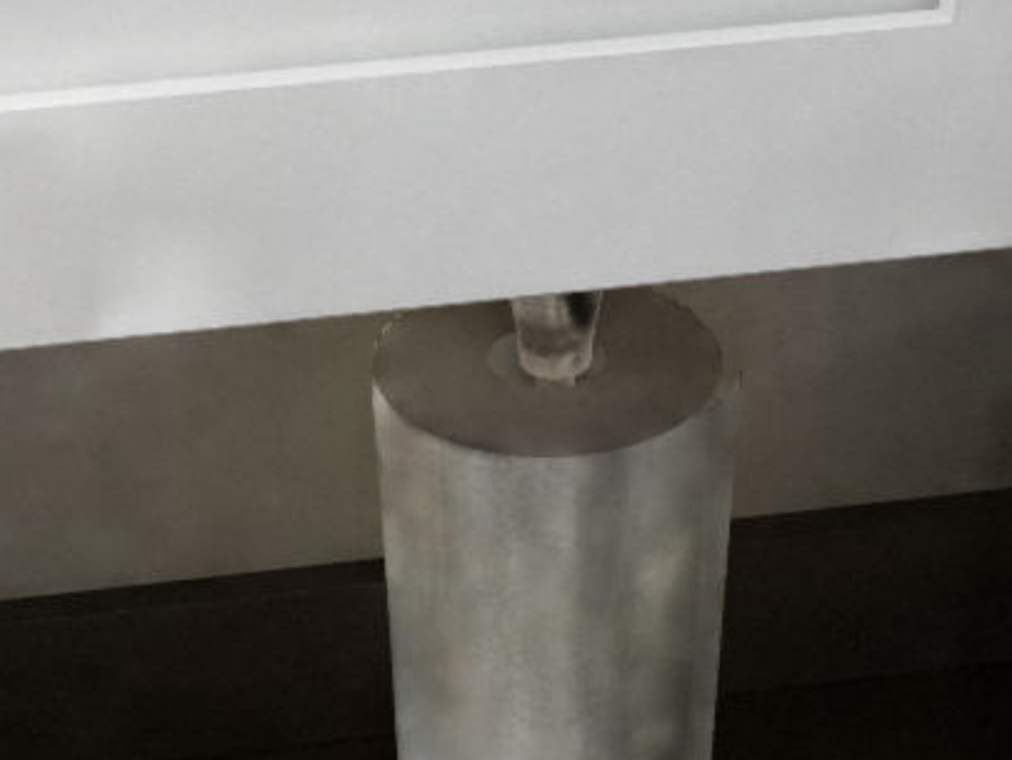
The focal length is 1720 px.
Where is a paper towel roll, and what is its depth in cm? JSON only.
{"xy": [558, 603], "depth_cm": 61.2}
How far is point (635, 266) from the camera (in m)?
0.389
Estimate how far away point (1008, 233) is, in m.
0.396
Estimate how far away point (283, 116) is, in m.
0.358
